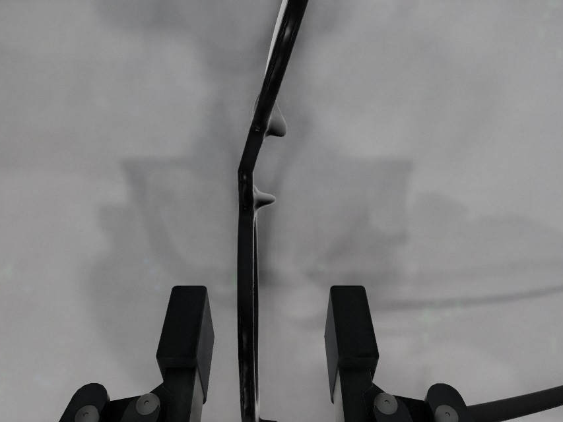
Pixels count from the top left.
<question>Give me the depth of point (138, 113).</question>
<answer>roughly 14 cm</answer>
<question>Which sits further from the lens, the black glasses near (247, 333) or point (532, 373)?</question>
<answer>point (532, 373)</answer>
<question>Looking at this photo, what's the depth of point (299, 324)?</question>
<answer>roughly 16 cm</answer>
<question>For this image, determine the depth of point (451, 57).</question>
<answer>roughly 14 cm</answer>
<question>I'd like the distance from the camera to point (461, 390).</question>
<answer>roughly 17 cm</answer>
<question>how far away is point (276, 242) from the camera in this shot</question>
<answer>roughly 15 cm</answer>
<question>How far off is point (451, 57) from the black glasses near (247, 333)?</question>
<answer>roughly 10 cm</answer>
